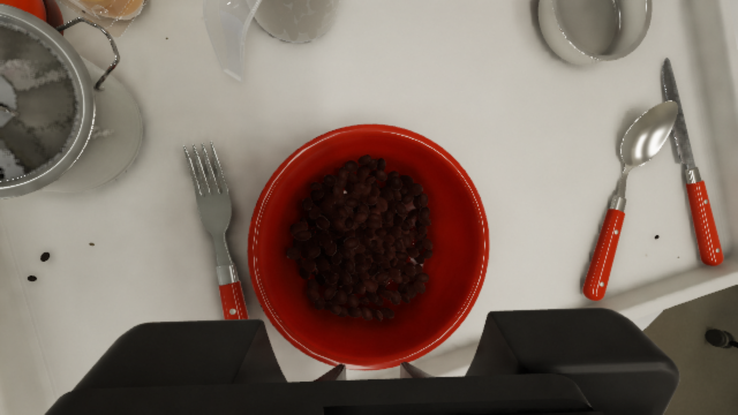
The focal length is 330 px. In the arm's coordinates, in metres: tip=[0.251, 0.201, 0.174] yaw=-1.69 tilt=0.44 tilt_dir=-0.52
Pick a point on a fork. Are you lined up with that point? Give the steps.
Fork: pixel (228, 283)
Where the gripper would land: (343, 298)
Error right in the image ≈ -0.085 m
Error up in the image ≈ 0.018 m
Image right, in the arm's axes = (cos(yaw), sin(yaw)) = (cos(-1.69), sin(-1.69)) = (-0.119, -0.993)
Image up, in the arm's axes = (-sin(yaw), cos(yaw)) = (0.993, -0.119)
Move = error right × image right + error up × image up = -0.085 × (-0.119, -0.993) + 0.018 × (0.993, -0.119) = (0.028, 0.082) m
Target = tip + move = (0.251, 0.201) + (0.028, 0.082) = (0.279, 0.283) m
Length of the move = √(0.028² + 0.082²) = 0.087 m
Lined up (within 0.02 m)? 0.087 ≥ 0.02, so no
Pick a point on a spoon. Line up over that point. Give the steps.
Spoon: pixel (650, 141)
Where the gripper would land: (343, 298)
Error right in the image ≈ 0.299 m
Error up in the image ≈ 0.124 m
Image right, in the arm's axes = (cos(yaw), sin(yaw)) = (cos(-1.69), sin(-1.69)) = (-0.119, -0.993)
Image up, in the arm's axes = (-sin(yaw), cos(yaw)) = (0.993, -0.119)
Move = error right × image right + error up × image up = 0.299 × (-0.119, -0.993) + 0.124 × (0.993, -0.119) = (0.088, -0.312) m
Target = tip + move = (0.251, 0.201) + (0.088, -0.312) = (0.339, -0.111) m
Length of the move = √(0.088² + (-0.312)²) = 0.324 m
Lined up already (within 0.02 m)? 0.324 ≥ 0.02, so no
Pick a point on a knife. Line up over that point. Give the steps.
Knife: pixel (708, 250)
Where the gripper would land: (343, 298)
Error right in the image ≈ 0.364 m
Error up in the image ≈ 0.016 m
Image right, in the arm's axes = (cos(yaw), sin(yaw)) = (cos(-1.69), sin(-1.69)) = (-0.119, -0.993)
Image up, in the arm's axes = (-sin(yaw), cos(yaw)) = (0.993, -0.119)
Move = error right × image right + error up × image up = 0.364 × (-0.119, -0.993) + 0.016 × (0.993, -0.119) = (-0.027, -0.363) m
Target = tip + move = (0.251, 0.201) + (-0.027, -0.363) = (0.224, -0.162) m
Length of the move = √((-0.027)² + (-0.363)²) = 0.364 m
Lined up already (within 0.02 m)? 0.364 ≥ 0.02, so no
